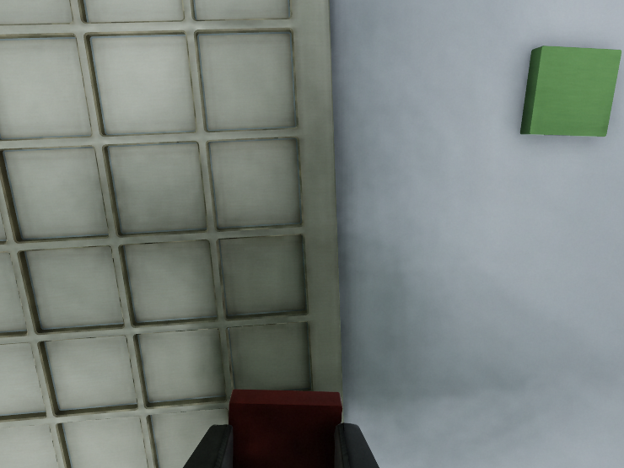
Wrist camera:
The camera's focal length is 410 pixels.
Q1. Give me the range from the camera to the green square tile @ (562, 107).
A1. About 5in

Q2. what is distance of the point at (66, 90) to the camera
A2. About 4in

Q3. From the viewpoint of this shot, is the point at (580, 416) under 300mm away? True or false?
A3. True

